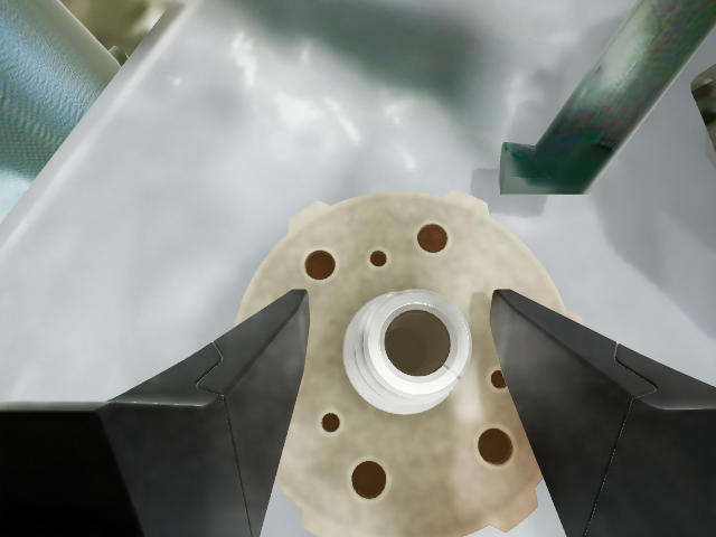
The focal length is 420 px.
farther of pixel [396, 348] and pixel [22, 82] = pixel [22, 82]
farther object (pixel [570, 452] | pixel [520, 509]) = pixel [520, 509]
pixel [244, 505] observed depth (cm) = 7.0
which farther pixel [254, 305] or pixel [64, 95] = pixel [64, 95]
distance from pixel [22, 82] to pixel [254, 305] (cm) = 21.3
